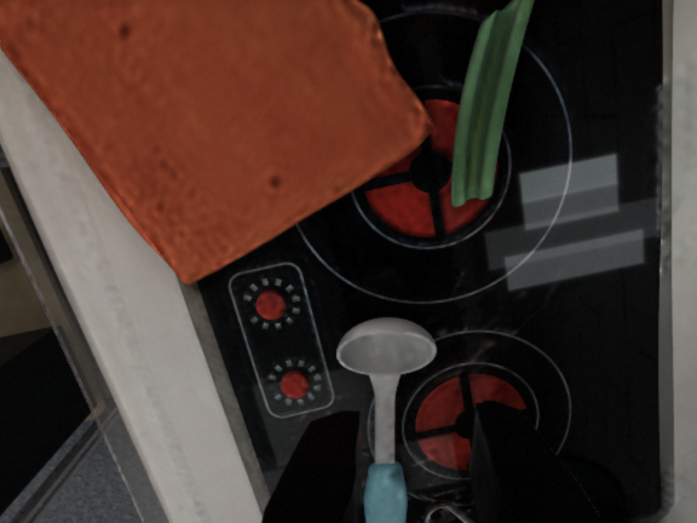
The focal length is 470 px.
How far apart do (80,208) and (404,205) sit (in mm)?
122

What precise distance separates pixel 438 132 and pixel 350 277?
0.064 m

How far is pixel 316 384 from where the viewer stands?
0.200 m

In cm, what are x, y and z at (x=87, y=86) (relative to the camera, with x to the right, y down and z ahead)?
(-8.5, -5.7, 15.9)

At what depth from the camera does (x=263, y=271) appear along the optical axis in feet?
0.607

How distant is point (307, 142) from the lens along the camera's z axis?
0.535 feet

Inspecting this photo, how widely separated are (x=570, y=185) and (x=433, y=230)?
0.055 m

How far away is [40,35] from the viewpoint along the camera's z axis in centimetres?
15.5

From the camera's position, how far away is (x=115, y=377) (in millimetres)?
204

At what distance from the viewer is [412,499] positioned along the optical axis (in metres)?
0.218

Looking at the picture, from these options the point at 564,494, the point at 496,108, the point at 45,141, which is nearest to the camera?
the point at 564,494

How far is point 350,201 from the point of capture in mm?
176

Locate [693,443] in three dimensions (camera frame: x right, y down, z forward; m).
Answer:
(0.166, 0.087, 0.214)

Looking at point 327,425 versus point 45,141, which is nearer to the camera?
point 327,425

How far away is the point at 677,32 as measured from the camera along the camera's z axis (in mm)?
160

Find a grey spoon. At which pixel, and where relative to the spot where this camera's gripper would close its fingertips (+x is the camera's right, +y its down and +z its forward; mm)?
[369,355], offset (-10, -11, 66)

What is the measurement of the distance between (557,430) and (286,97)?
18.1cm

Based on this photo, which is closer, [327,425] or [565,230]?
[327,425]
